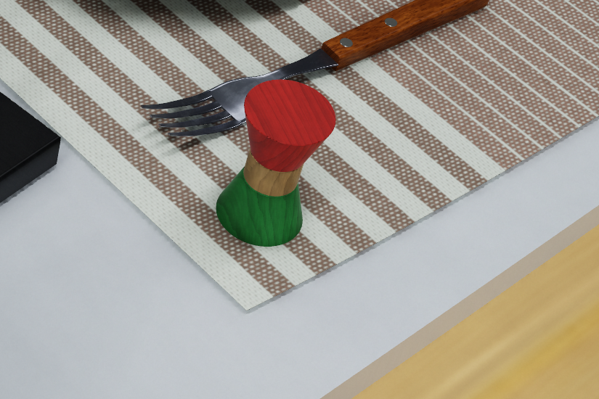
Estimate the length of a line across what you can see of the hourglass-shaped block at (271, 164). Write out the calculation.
Real size ≈ 6.8 cm
Edge pixels: (246, 243), (299, 82)
Apparent size = √((299 − 246)² + (243 − 82)²) = 169 px
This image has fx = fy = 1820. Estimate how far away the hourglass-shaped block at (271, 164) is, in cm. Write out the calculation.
Distance = focal length × real size ÷ apparent size = 1820 × 6.8 ÷ 169 = 73.2 cm
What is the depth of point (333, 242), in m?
0.734
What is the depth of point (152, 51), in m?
0.792
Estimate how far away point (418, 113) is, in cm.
79.6
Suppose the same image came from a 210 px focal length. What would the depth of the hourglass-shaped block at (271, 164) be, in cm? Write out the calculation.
Distance = focal length × real size ÷ apparent size = 210 × 6.8 ÷ 169 = 8.4 cm
